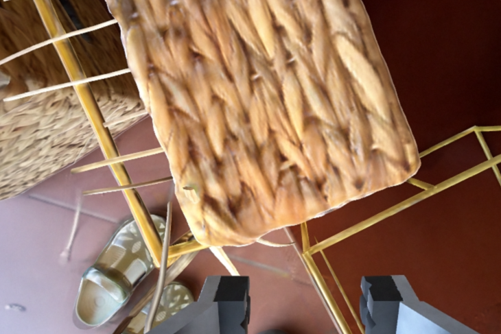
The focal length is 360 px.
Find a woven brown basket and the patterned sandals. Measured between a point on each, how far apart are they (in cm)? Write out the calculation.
Woven brown basket: at (300, 97), depth: about 20.8 cm
Patterned sandals: at (128, 258), depth: about 60.0 cm
Gap across the image: about 32.3 cm
Depth gap = 60.0 - 20.8 = 39.2 cm
Distance = sqrt(gap across the image^2 + depth gap^2) = sqrt(32.3^2 + 39.2^2) = 50.8 cm
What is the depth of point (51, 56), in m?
0.376
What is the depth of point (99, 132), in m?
0.219
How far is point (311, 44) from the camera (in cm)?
20.2
